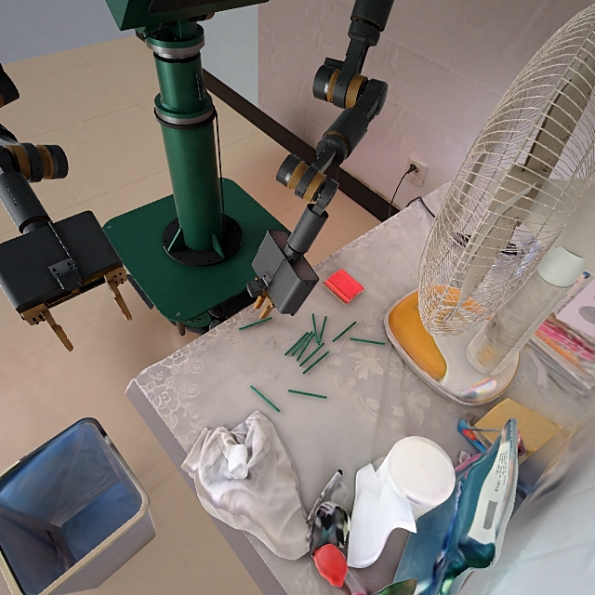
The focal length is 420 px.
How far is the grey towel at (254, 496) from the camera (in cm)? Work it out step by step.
Actual size ≈ 22.9 cm
Edge pixels: (218, 427), (286, 558)
Size in the image = √((286 − 218)² + (558 − 427)²) = 148 px
Distance from the camera = focal length × actual size ÷ size in the image = 420 × 22.9 ÷ 148 = 65.0 cm
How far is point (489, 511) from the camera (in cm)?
57.0
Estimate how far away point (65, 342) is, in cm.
53.3
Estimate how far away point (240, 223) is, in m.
1.406
